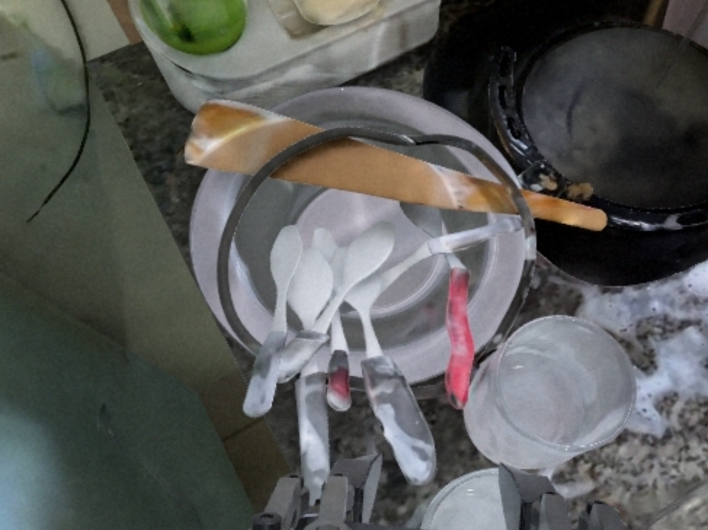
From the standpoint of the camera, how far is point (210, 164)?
398mm

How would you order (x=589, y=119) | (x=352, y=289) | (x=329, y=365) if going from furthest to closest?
(x=589, y=119) > (x=352, y=289) > (x=329, y=365)

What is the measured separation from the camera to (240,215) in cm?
38.1

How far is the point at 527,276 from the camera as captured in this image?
1.166 ft

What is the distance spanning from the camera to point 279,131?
0.407m

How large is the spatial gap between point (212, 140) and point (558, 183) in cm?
27.2

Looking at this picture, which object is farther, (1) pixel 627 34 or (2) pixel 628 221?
(1) pixel 627 34

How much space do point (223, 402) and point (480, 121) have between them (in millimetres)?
902

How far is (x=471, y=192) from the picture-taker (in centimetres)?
38.3

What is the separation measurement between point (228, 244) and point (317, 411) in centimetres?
12.6

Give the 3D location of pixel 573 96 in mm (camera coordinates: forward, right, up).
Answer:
(542, 214, 163)

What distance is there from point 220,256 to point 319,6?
0.203m

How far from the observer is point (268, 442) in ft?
3.987

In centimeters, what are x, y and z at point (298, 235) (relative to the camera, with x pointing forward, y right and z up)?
(40.2, -3.8, 1.9)

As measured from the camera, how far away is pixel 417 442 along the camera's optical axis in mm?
306

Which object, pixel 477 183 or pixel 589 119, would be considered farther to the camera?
pixel 589 119

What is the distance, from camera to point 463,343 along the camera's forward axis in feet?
1.091
